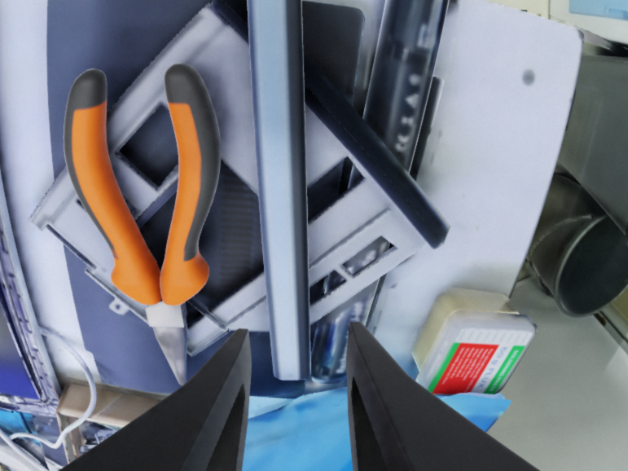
Is the grey drive bracket near (364, 221) or is the orange needle nose pliers near (82, 151) the farther one from the camera? Answer in a sentence.
The grey drive bracket is deeper.
Can you see whether the point at (134, 191) or the point at (529, 10) is farther from the camera? Tell me briefly.
The point at (529, 10), I'd say.
Would the point at (285, 279) be more than 11 cm from the camera in this shot?
yes
How far from the camera would you say the point at (33, 440) is? Use cm. Round it. Tell me briefly.
Roughly 26 cm from the viewpoint.
What's the camera's distance to the point at (556, 464)? Use cm. Round it. Tell me briefly.
78 cm.
Tell me the distance between the orange needle nose pliers near (82, 151) and the grey drive bracket near (364, 221). Use cm. Round it. Tell me briefly.
Straight line: 12 cm.
Can you measure the point at (285, 279) to the point at (556, 464)? Use cm. Round it. Tell me briefly.
Looks like 97 cm.
What's the range from the camera to the point at (340, 438)? Use cm. Round it. Tell me briefly.
Depth: 21 cm.
